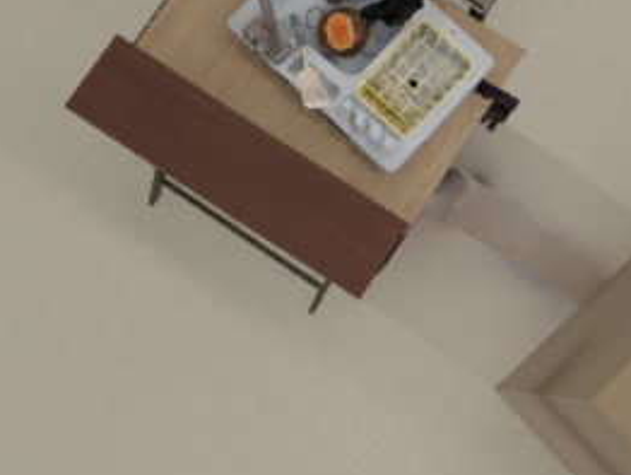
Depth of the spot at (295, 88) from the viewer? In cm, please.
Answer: 201
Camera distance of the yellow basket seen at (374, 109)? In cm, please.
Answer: 195
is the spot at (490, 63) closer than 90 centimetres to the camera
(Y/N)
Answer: N.
